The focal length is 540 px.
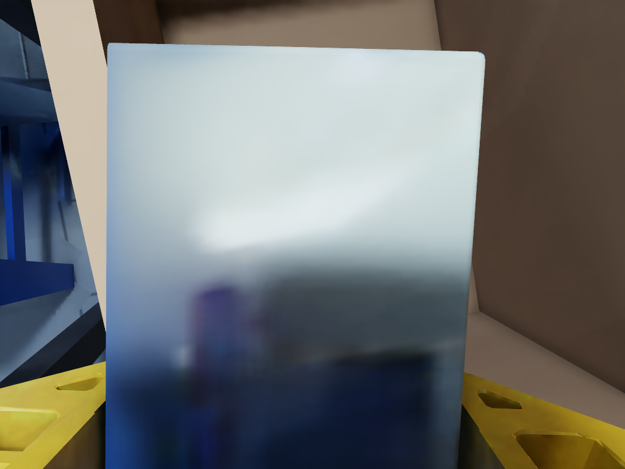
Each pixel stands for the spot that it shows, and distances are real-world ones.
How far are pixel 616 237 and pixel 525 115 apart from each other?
0.087 metres

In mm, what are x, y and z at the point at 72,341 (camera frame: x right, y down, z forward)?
(-297, 132, 672)

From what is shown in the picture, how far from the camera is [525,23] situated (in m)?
0.273

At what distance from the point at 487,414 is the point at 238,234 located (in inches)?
1.68

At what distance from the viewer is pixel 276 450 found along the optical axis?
7.4 cm

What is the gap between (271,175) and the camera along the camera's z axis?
0.068 meters

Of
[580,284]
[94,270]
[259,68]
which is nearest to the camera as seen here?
[259,68]

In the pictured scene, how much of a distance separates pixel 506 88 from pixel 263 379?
0.910 feet

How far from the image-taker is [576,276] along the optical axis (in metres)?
0.270

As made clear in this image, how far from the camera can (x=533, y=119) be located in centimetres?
28.2

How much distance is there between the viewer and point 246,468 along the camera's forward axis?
7.4 cm

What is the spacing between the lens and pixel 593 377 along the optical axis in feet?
0.882

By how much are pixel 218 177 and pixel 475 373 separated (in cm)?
26.5

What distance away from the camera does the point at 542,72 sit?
0.266 metres

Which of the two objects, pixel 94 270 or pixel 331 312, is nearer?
pixel 331 312

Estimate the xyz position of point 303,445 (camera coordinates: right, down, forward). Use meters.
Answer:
(-0.001, 0.029, 0.074)

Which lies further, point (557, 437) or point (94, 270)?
point (94, 270)

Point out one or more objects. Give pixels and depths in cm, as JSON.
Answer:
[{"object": "blue carton", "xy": [307, 175], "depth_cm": 6.8}]
